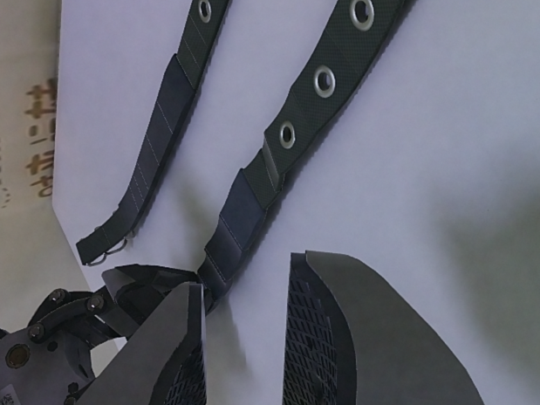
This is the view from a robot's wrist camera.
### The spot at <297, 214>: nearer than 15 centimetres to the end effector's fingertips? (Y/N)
Y

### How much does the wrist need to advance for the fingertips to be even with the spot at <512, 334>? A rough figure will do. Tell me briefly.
Close to 1 centimetre.

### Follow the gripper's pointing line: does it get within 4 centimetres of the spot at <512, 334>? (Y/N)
N

